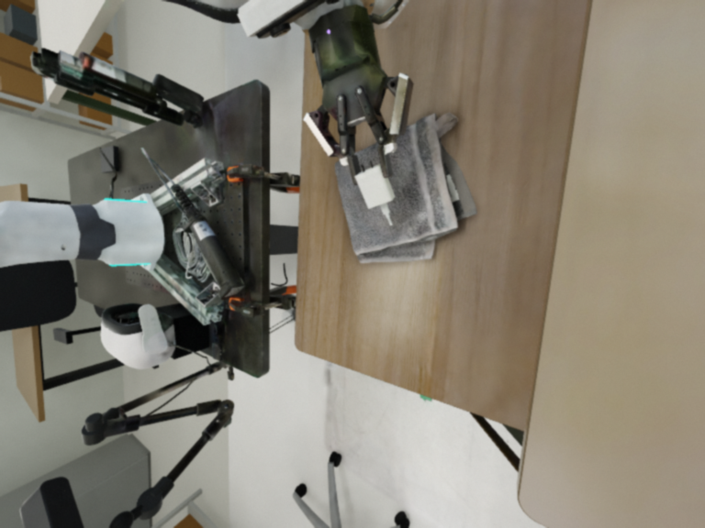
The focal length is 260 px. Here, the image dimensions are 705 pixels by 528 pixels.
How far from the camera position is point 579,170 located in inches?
8.03

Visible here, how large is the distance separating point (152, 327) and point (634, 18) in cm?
71.9

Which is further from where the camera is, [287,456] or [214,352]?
[287,456]

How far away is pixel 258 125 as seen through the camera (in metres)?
0.503

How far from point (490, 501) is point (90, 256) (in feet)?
5.037

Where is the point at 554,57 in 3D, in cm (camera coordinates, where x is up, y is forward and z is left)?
(24.2, 30.6, -23.7)

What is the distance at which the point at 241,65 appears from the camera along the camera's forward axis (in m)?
1.599

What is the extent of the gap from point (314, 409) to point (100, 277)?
118.4 cm

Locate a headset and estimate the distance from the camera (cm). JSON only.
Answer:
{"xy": [126, 329], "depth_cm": 48.7}

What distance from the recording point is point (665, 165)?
0.182m

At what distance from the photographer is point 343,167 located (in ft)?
1.404

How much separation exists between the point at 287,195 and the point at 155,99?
984mm

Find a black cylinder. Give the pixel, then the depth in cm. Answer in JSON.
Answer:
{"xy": [207, 239], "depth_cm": 51.9}

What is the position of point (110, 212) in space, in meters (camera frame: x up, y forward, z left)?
(0.109, 0.548, 0.507)

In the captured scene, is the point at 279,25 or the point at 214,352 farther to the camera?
the point at 214,352

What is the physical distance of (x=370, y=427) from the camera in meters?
1.303

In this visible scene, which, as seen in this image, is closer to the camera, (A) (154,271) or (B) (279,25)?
(B) (279,25)

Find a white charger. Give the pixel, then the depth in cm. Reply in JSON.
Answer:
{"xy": [379, 187], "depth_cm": 33.9}

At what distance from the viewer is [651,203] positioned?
0.186 metres

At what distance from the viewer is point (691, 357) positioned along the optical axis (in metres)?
0.182
